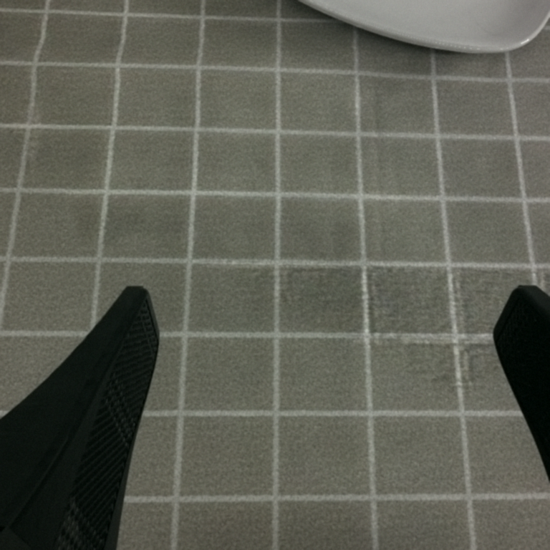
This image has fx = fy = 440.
Seen from the camera, the point at (233, 308) lies at a depth of 233 mm.
The point at (374, 77) sits 266 mm from the camera.
Measured in 3D, the distance from the point at (374, 77) to the point at (115, 419) is 244 mm.
Between the point at (147, 3) and the point at (353, 419), the greater distance from the camera belongs to the point at (147, 3).
Of the point at (314, 164) and the point at (115, 419), the camera is farther from the point at (314, 164).
The distance separating the point at (314, 164) and the point at (147, 3) is roughly 147 mm.
The segment joining the point at (353, 419) and the point at (81, 59) has a length of 254 mm.
Relative to the camera, the point at (81, 59) sits at a depth of 259 mm.
